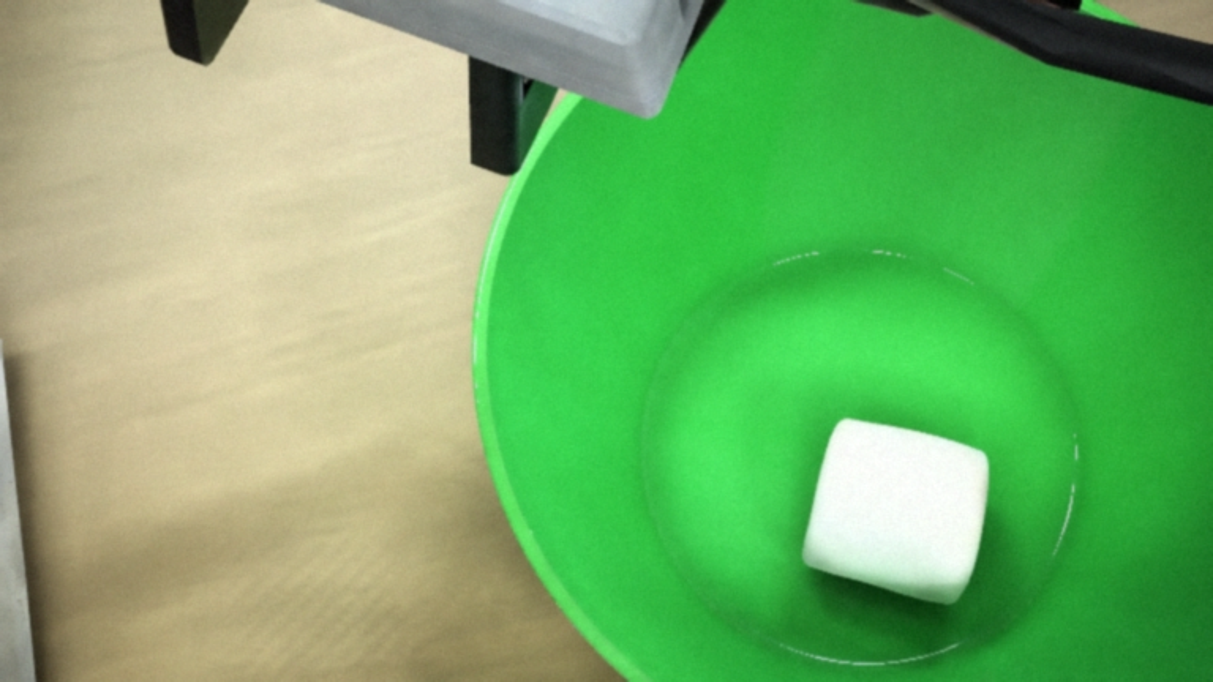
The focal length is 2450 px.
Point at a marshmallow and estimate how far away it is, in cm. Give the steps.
Position in the image: (891, 483)
Edges: (816, 489), (982, 530)
Size in pixels = sqrt((982 - 816)^2 + (530 - 489)^2) = 171 px
True size: about 3.2 cm
Depth = focal length * true size / size in pixels = 2450 * 3.2 / 171 = 45.8 cm
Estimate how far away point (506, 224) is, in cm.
43.5
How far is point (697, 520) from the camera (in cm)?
48.5
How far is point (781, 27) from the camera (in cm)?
46.6
